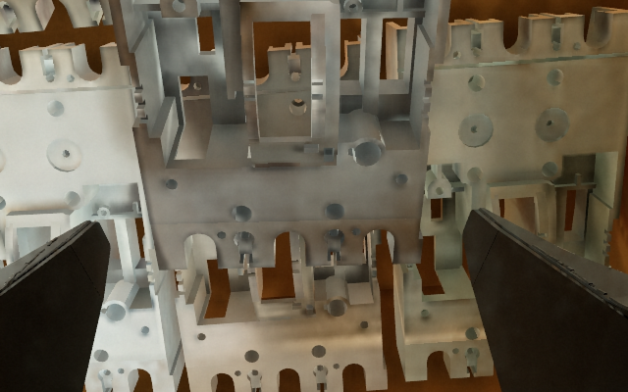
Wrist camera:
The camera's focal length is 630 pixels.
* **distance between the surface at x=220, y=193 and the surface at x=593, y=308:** 10.0 centimetres
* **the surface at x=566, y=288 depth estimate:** 10.2 centimetres
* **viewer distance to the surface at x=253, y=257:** 17.9 centimetres
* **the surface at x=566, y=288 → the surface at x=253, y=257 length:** 9.7 centimetres
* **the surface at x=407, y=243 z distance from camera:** 17.8 centimetres
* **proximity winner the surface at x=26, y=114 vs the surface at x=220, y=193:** the surface at x=220, y=193
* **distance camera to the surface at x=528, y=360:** 12.0 centimetres
